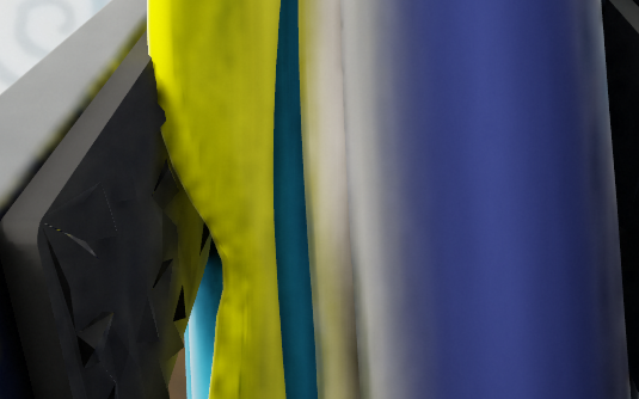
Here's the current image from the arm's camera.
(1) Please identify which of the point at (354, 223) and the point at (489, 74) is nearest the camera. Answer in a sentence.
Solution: Of the point at (354, 223) and the point at (489, 74), the one in front from the camera's view is the point at (489, 74).
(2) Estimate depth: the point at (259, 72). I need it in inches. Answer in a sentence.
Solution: The photo places the point at (259, 72) at a depth of 2.8 inches.
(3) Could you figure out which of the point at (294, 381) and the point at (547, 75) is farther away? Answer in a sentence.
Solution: Looking at the point at (294, 381) and the point at (547, 75), the one further back is the point at (294, 381).
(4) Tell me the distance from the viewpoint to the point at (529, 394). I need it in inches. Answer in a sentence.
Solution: The z-distance from the camera to the point at (529, 394) is 1.3 inches.
